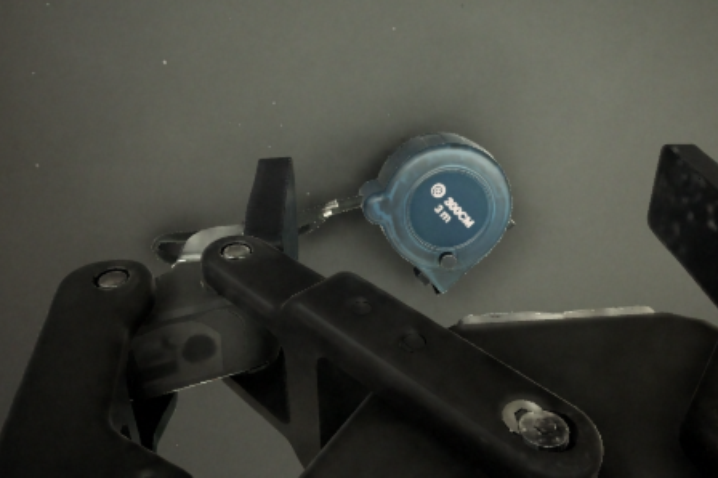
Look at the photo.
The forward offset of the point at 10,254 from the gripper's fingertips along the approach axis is 0.11 m.
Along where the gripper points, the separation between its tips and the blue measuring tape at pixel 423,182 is 0.11 m.
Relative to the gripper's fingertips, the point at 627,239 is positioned 0.12 m to the right, 0.11 m down and 0.14 m forward.
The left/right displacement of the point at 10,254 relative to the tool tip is 0.18 m to the left.
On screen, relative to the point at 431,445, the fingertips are higher.
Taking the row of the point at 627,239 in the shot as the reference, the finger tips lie above it.
